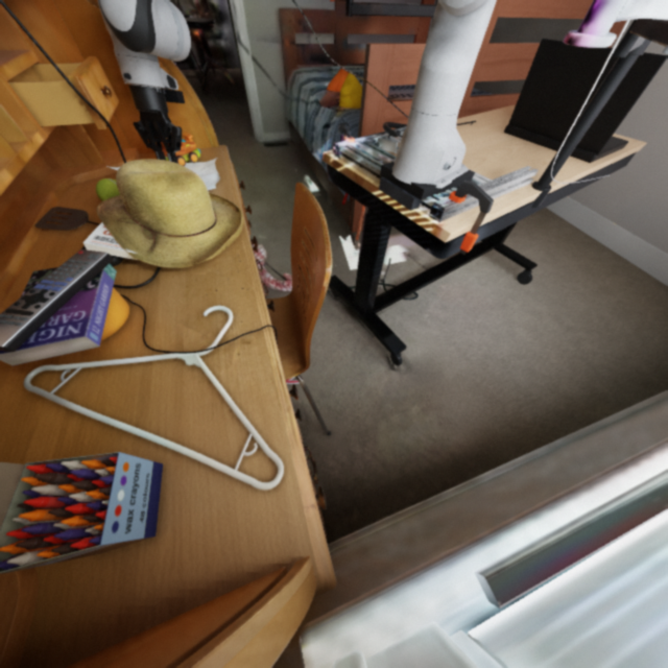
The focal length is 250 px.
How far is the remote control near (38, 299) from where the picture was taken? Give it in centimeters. 34.5 centimeters
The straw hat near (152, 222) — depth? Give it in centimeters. 50.5 centimeters
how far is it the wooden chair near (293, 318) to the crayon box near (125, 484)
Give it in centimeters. 68.0 centimeters
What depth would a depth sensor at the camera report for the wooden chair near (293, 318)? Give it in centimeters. 89.2 centimeters
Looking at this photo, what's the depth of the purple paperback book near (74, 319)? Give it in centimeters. 34.9 centimeters
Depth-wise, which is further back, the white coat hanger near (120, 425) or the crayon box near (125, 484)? The white coat hanger
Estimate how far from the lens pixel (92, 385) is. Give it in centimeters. 37.3 centimeters
